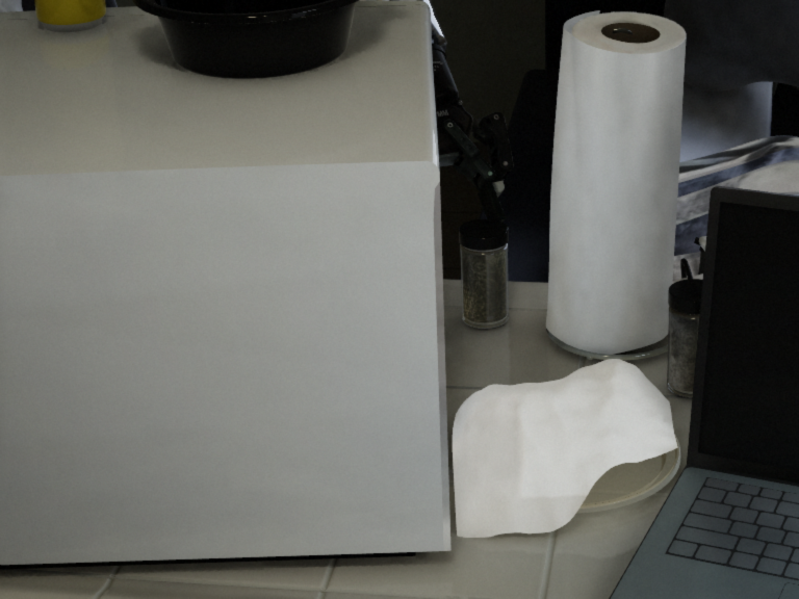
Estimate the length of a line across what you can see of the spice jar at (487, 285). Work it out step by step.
Real span: about 4.2 cm
Edges: (461, 286), (508, 285)
Span in pixels = sqrt((508 - 461)^2 + (286 - 285)^2) = 47 px
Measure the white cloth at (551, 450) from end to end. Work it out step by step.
Real span: about 17.1 cm
Edges: (453, 472), (672, 425)
Span in pixels = sqrt((672 - 453)^2 + (472 - 425)^2) = 224 px
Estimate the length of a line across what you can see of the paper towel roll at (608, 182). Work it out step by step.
Real span: about 10.6 cm
Edges: (551, 179), (678, 186)
Span in pixels = sqrt((678 - 551)^2 + (186 - 179)^2) = 127 px
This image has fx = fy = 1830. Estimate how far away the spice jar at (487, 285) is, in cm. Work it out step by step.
Depth = focal length * real span / span in pixels = 1830 * 4.2 / 47 = 163.5 cm
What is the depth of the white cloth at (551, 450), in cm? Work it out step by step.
Depth = focal length * real span / span in pixels = 1830 * 17.1 / 224 = 139.7 cm
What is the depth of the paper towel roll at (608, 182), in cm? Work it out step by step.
Depth = focal length * real span / span in pixels = 1830 * 10.6 / 127 = 152.7 cm
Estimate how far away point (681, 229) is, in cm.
257.0
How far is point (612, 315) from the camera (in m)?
1.553
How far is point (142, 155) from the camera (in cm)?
118.7
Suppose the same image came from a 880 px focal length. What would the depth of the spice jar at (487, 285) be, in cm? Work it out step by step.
Depth = focal length * real span / span in pixels = 880 * 4.2 / 47 = 78.6 cm
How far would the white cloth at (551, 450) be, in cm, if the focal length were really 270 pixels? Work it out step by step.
Depth = focal length * real span / span in pixels = 270 * 17.1 / 224 = 20.6 cm
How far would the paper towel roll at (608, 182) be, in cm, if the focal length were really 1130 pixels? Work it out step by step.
Depth = focal length * real span / span in pixels = 1130 * 10.6 / 127 = 94.3 cm
